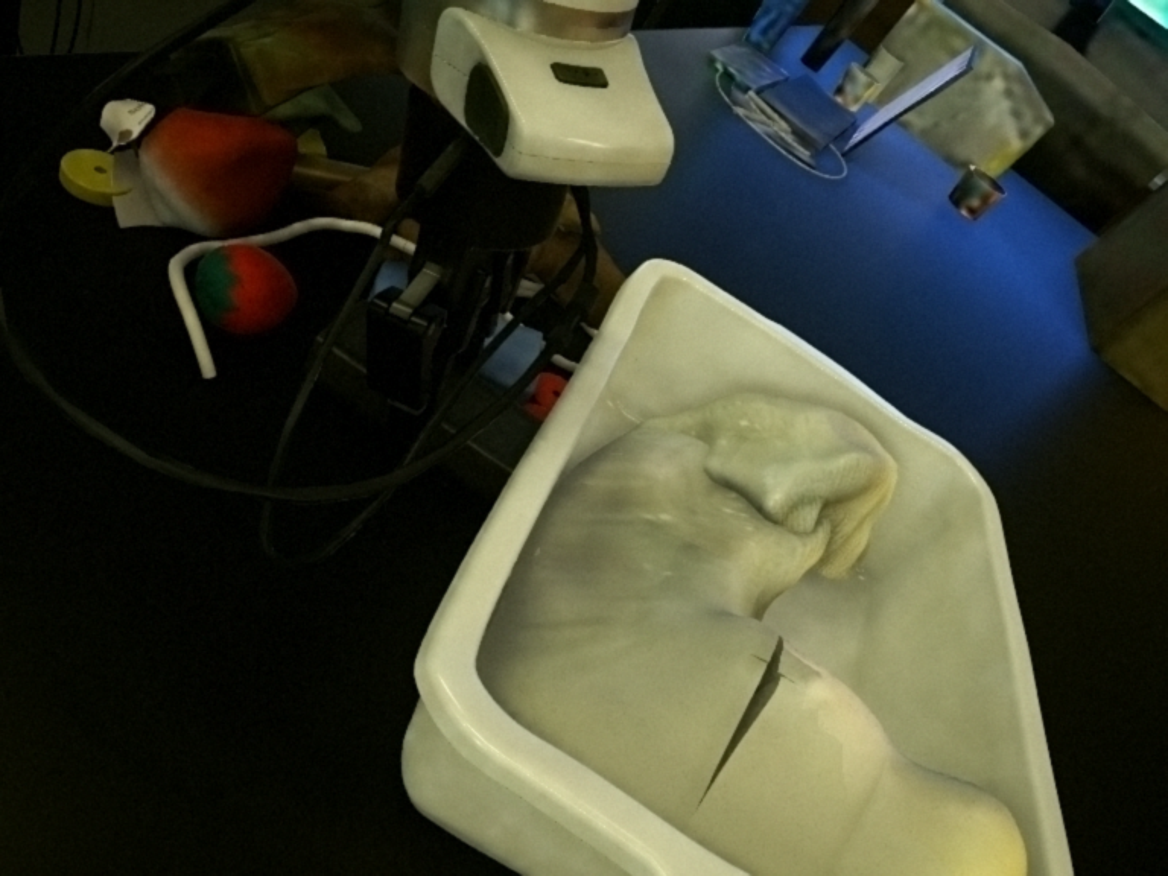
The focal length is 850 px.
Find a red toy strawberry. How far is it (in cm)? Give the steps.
Location: (241, 295)
Edge pixels: (209, 322), (275, 257)
Apparent span = √((275 - 209)² + (322 - 257)²) = 93 px
True span ≈ 4.7 cm
Distance = focal length × true span / apparent span = 850 × 4.7 / 93 = 43.0 cm
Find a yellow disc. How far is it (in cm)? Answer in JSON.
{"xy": [82, 169], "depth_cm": 45.5}
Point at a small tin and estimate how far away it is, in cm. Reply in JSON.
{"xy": [968, 196], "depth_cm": 147.4}
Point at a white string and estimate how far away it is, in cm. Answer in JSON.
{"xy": [181, 289], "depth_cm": 40.3}
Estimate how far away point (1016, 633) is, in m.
0.432
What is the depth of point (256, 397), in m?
0.427
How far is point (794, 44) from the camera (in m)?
1.725
